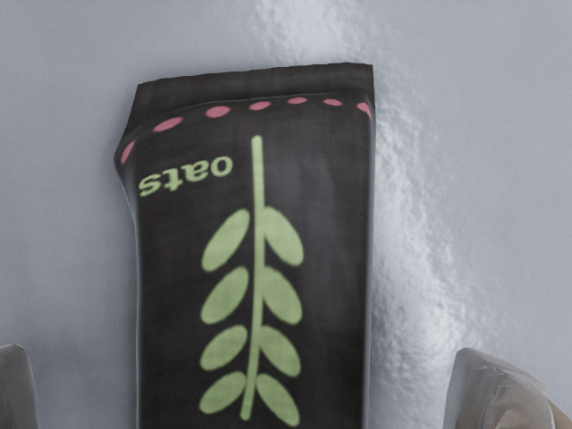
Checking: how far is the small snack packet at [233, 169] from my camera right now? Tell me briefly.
In this image, the depth of the small snack packet at [233, 169] is roughly 0.111 m.
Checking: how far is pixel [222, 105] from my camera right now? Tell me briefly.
In this image, the depth of pixel [222, 105] is roughly 0.115 m.
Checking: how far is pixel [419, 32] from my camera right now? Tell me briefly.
In this image, the depth of pixel [419, 32] is roughly 0.125 m.
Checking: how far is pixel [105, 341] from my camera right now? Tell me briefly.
In this image, the depth of pixel [105, 341] is roughly 0.135 m.
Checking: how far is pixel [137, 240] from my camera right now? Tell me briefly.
In this image, the depth of pixel [137, 240] is roughly 0.119 m.
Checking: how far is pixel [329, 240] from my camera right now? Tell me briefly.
In this image, the depth of pixel [329, 240] is roughly 0.114 m.
